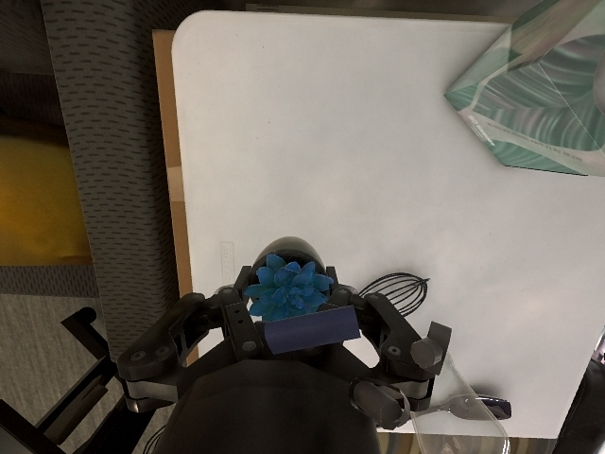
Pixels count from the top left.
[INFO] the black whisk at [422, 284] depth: 13.6 inches
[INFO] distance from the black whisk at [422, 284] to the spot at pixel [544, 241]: 6.9 inches
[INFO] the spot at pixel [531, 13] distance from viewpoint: 10.2 inches
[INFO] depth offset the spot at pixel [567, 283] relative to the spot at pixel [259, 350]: 10.1 inches
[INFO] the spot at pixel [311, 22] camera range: 11.3 inches
